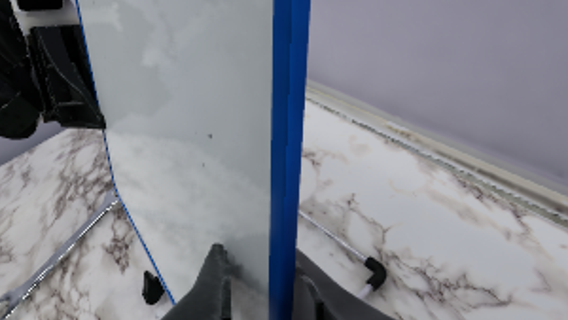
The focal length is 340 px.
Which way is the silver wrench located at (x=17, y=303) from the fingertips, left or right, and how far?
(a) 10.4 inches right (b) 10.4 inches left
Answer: b
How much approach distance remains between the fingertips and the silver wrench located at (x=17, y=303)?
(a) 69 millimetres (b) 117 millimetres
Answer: b
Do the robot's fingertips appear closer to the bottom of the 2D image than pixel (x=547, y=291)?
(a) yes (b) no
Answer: b
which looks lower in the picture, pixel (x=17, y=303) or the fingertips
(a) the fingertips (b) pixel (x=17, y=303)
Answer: b
